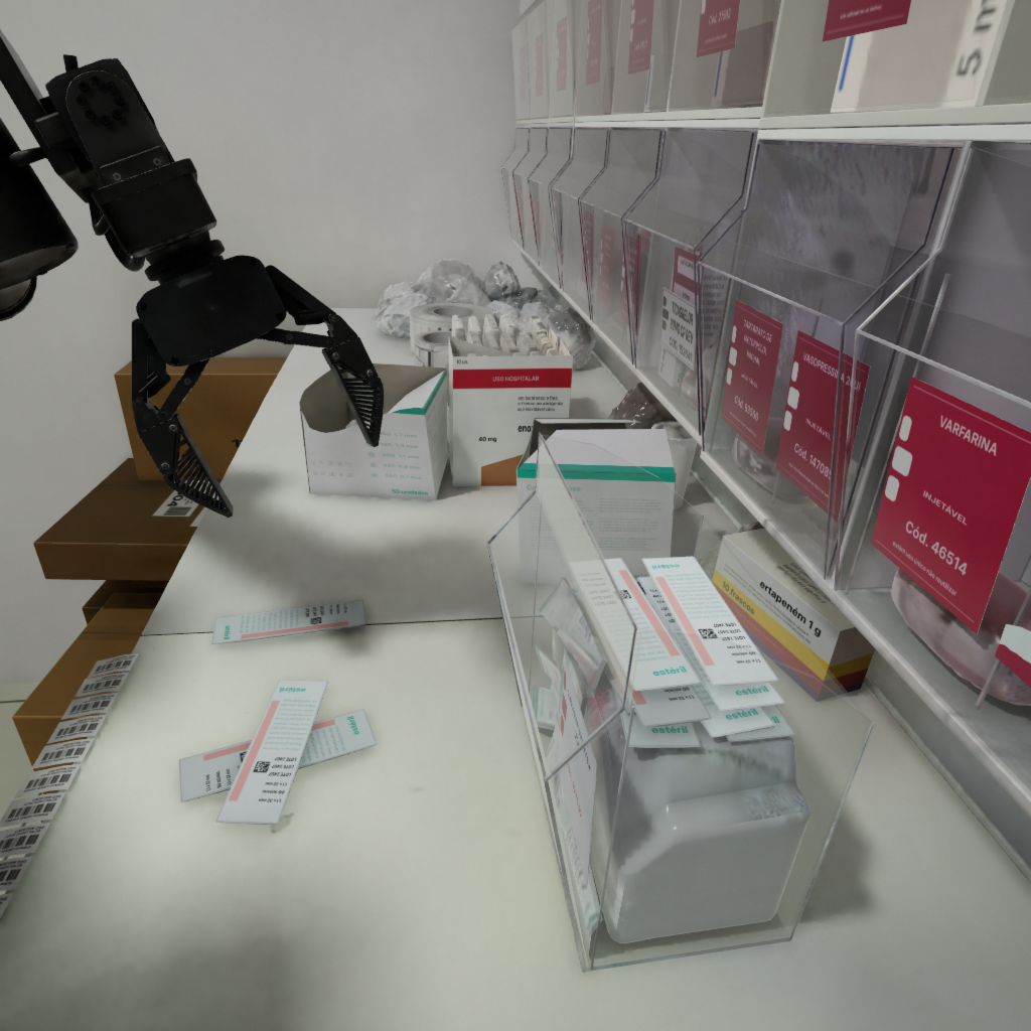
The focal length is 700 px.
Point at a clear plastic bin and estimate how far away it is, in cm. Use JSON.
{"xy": [724, 846], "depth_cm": 33.0}
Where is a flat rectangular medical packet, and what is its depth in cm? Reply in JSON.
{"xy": [283, 729], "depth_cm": 48.0}
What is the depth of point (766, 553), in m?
0.605
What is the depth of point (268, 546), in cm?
72.0
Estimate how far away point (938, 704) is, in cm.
32.0
